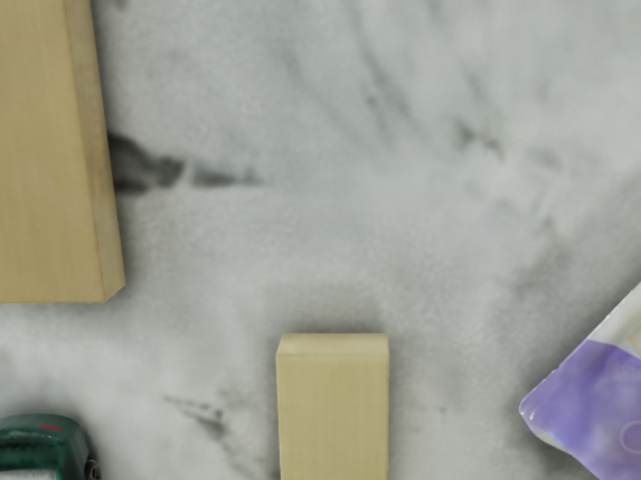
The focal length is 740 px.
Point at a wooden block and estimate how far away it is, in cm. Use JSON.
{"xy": [351, 423], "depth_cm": 16.8}
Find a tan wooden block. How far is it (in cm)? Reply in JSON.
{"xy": [25, 241], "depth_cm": 15.3}
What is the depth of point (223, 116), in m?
0.161
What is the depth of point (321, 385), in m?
0.165
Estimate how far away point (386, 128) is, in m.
0.162
